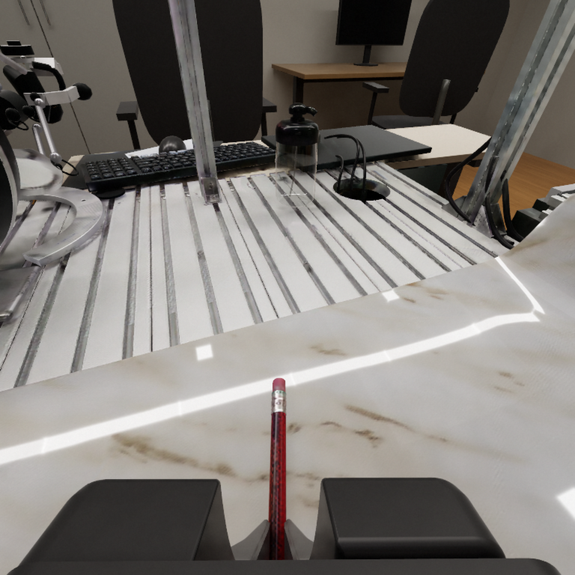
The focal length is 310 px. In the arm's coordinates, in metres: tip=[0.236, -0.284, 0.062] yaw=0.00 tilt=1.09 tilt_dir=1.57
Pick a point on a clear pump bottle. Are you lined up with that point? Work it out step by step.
Clear pump bottle: pixel (292, 159)
Spot straight below the gripper: (277, 556)
Error right in the picture ~ 0.015 m
Error up in the picture ~ 0.423 m
Picture right, in the arm's axes = (cos(yaw), sin(yaw)) = (cos(0.00), sin(0.00)) = (1.000, 0.000)
Picture up, in the arm's axes = (-sin(yaw), cos(yaw)) = (0.000, 1.000)
Move = error right * picture right + error up * picture up = 0.015 * (1.000, 0.000) + 0.423 * (0.000, 1.000) = (0.015, 0.423) m
Goal = tip + move = (0.236, -0.284) + (0.015, 0.423) = (0.251, 0.139) m
Distance to move = sqrt(0.015**2 + 0.423**2) = 0.423 m
Lined up (within 0.02 m)? 0.423 >= 0.02, so no
